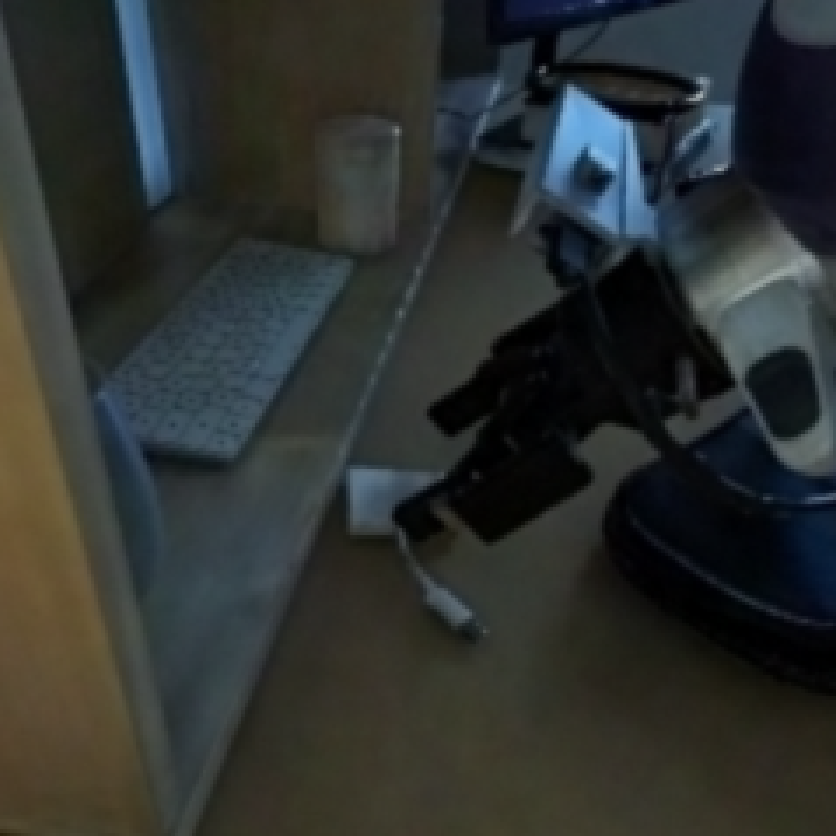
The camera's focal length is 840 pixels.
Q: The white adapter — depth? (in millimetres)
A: approx. 448 millimetres
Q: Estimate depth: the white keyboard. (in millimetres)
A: approx. 609 millimetres
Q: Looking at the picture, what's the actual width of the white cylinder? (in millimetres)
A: approx. 63 millimetres
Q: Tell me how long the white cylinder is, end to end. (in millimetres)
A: approx. 107 millimetres
